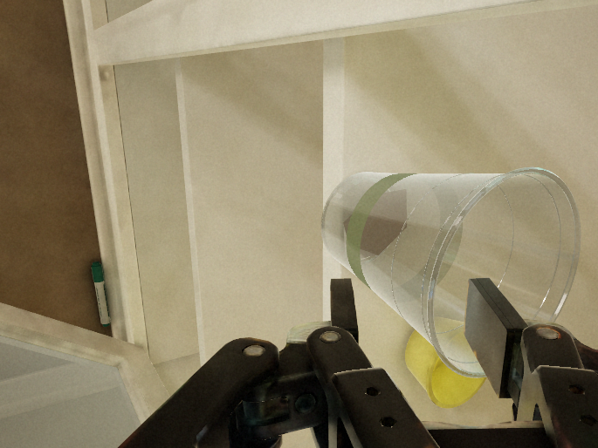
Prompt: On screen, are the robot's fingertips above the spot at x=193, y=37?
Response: No.

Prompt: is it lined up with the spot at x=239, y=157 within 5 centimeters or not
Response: No.

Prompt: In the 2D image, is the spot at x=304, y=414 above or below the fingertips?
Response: Below.

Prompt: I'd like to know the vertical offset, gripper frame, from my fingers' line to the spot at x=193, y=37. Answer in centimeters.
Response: Up 9.9 centimeters.

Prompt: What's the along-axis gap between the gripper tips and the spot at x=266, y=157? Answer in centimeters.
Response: Roughly 40.6 centimeters.

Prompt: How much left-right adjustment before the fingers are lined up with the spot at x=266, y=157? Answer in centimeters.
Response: Left 9.1 centimeters.

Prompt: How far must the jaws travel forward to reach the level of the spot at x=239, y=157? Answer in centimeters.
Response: Roughly 38.9 centimeters.

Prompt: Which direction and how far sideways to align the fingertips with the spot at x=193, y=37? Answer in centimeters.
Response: Left 12.2 centimeters.

